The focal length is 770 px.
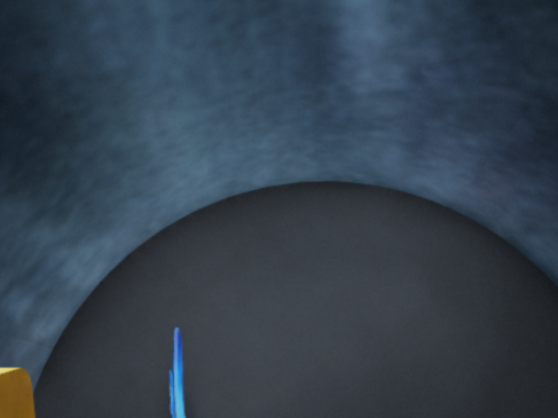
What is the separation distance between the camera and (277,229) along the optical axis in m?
0.333

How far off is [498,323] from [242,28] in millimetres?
175

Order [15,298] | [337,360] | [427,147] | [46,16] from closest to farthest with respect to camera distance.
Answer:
[46,16] < [15,298] < [427,147] < [337,360]

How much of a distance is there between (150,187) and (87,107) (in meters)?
0.068

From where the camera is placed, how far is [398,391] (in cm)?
31.7

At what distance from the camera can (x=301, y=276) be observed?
328 mm

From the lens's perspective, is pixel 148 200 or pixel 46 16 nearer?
pixel 46 16

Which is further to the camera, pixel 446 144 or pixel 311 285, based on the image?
pixel 311 285

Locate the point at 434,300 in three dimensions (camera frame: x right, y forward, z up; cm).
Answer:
(6.6, 32.6, -3.9)

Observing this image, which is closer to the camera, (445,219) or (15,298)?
(15,298)

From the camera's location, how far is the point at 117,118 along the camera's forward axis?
246mm

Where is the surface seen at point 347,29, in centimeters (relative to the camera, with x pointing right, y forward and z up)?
(2.1, 23.6, 5.5)

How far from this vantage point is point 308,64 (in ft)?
0.829

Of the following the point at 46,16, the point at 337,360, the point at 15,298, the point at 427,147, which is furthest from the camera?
the point at 337,360

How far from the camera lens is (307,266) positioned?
1.080 ft

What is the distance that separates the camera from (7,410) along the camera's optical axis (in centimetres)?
8.0

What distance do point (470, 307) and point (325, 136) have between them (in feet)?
0.321

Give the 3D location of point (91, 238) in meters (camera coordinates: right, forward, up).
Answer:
(-0.072, 0.296, -0.012)

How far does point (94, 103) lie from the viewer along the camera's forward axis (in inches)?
9.17

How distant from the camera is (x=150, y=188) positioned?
29.6cm

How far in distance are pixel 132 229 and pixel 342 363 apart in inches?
4.07

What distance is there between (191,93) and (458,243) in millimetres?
143

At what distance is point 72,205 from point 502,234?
180 mm
